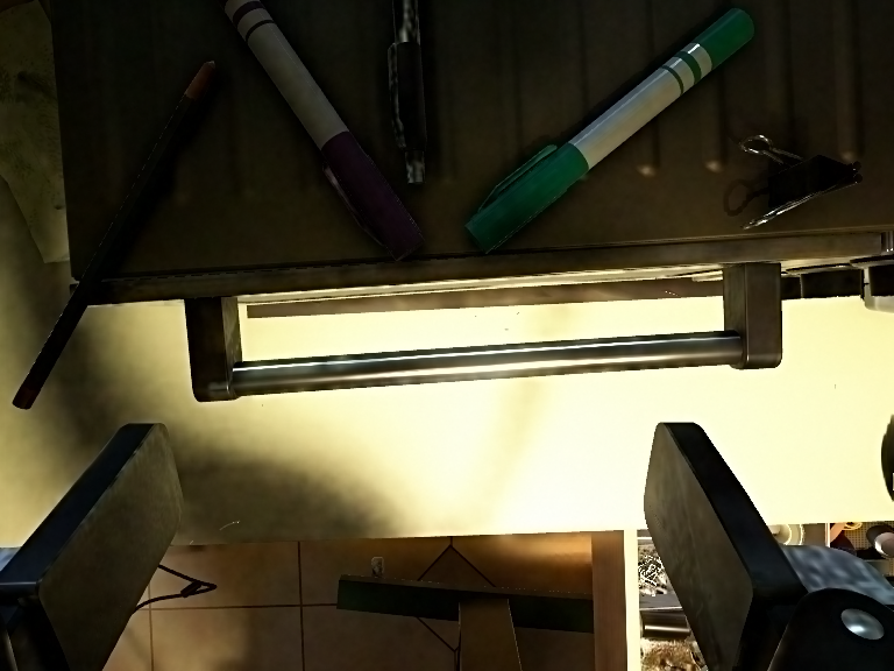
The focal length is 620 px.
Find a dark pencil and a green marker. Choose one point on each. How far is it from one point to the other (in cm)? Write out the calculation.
Dark pencil: pixel (194, 98), depth ≈ 25.6 cm
Green marker: pixel (517, 199), depth ≈ 24.9 cm
Offset in the image plane ≈ 13.8 cm
Depth offset = 25.6 - 24.9 = 0.7 cm
Distance = sqrt(offset in the image plane^2 + depth offset^2) = sqrt(13.8^2 + 0.7^2) = 13.8 cm
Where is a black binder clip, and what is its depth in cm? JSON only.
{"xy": [818, 183], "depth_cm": 22.9}
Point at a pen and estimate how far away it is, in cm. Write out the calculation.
Pixel: (402, 80)
Edge pixels: (390, 94), (423, 91)
Size in pixels = sqrt((423 - 390)^2 + (94 - 91)^2) = 33 px
Real size ≈ 1.4 cm
Distance from the camera = focal length * real size / size in pixels = 620 * 1.4 / 33 = 26.3 cm
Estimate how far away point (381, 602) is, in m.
1.341
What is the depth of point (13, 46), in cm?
50.5
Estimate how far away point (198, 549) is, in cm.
146.9
